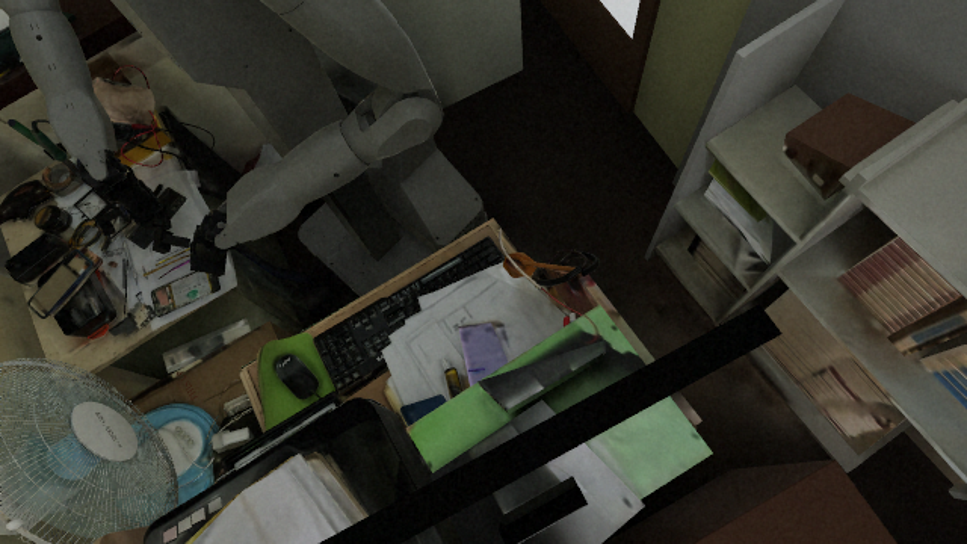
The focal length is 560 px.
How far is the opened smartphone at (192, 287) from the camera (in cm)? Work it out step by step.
Actual size: about 9.6 cm
Endpoints: (172, 296), (209, 280)
Size in pixels = sqrt((209 - 172)^2 + (296 - 280)^2) = 40 px
Distance from the camera = focal length * actual size / size in pixels = 560 * 9.6 / 40 = 134.4 cm
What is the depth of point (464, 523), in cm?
79.8
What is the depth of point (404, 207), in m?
1.778
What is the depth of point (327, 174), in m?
0.999
